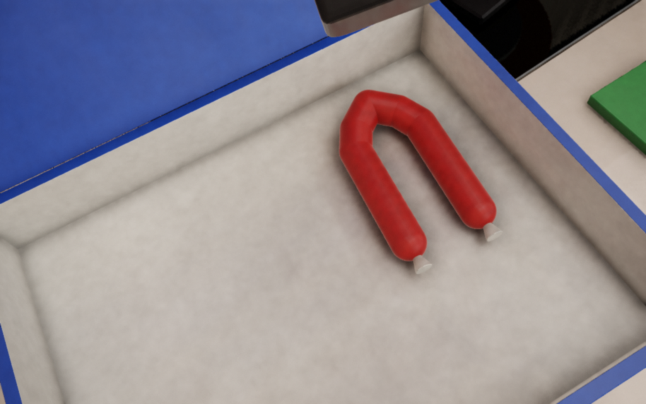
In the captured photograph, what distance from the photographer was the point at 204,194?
237 mm

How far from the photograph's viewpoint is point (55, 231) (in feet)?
0.770

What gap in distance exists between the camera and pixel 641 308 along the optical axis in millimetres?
201

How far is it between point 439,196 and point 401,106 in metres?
0.041

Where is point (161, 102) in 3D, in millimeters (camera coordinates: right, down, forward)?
(-63, -39, 219)

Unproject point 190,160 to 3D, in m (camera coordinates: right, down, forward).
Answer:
(-0.058, -0.018, 0.243)

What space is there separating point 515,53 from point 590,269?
0.197 meters

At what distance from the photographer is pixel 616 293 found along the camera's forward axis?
20.4 cm

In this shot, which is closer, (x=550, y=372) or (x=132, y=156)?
(x=550, y=372)

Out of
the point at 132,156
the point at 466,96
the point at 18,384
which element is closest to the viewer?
the point at 18,384

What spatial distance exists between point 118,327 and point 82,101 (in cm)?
8.6

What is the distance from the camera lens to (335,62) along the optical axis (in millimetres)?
240

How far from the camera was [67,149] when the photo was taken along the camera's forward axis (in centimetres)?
21.3

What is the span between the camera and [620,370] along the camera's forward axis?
0.164m

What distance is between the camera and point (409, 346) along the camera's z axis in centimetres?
20.1

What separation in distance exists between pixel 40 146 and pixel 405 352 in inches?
6.09

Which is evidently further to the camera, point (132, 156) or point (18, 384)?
point (132, 156)
